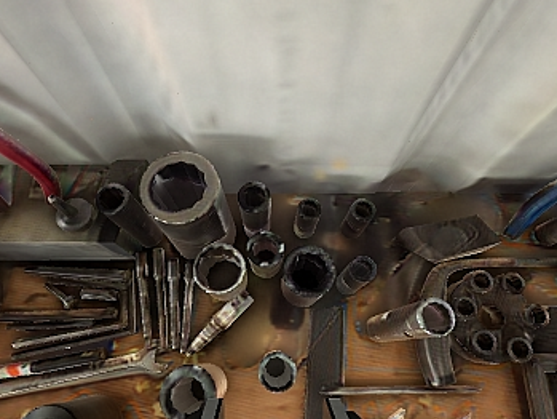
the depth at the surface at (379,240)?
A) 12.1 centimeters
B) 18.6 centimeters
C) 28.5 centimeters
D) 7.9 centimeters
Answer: C
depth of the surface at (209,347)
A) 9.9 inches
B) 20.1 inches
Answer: A
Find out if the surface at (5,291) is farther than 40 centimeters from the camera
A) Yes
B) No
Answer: B
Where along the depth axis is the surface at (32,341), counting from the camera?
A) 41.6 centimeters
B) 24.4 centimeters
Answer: B
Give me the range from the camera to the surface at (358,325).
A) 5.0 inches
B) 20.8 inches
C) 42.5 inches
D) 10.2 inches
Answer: D
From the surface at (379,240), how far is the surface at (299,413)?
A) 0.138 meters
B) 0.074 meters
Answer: A
